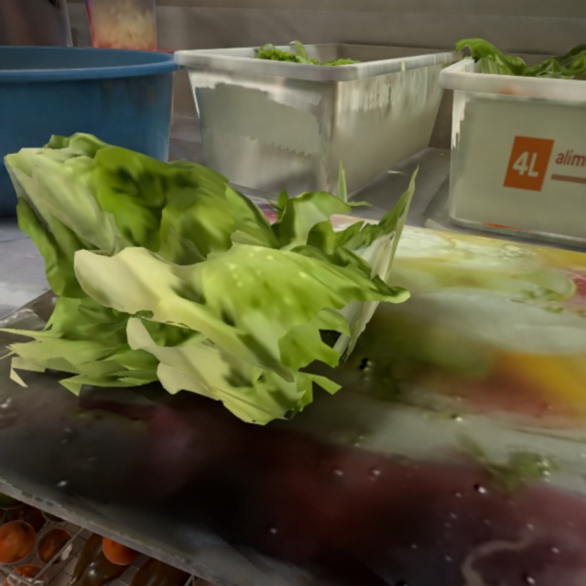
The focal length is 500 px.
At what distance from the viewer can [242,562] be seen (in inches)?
5.79

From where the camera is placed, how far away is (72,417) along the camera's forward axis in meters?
0.20

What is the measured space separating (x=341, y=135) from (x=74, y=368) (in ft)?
0.95

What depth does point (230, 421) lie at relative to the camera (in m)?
0.20

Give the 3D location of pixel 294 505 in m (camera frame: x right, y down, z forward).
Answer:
(0.000, 0.070, 0.165)

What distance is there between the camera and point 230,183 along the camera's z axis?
48.2 centimetres

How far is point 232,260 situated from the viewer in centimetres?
17.3

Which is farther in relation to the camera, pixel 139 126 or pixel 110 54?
pixel 110 54

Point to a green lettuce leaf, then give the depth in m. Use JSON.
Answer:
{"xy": [295, 229], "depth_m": 0.244}

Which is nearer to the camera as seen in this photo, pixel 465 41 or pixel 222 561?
pixel 222 561

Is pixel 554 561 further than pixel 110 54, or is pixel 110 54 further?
pixel 110 54

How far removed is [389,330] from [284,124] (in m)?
0.23

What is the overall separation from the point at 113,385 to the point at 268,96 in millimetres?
286

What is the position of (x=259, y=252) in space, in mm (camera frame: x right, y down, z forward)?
(-12, -14, 177)

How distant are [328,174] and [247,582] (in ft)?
1.10

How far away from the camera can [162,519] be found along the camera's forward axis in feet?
0.52

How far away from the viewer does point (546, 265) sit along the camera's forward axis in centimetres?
33.5

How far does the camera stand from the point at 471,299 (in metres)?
0.29
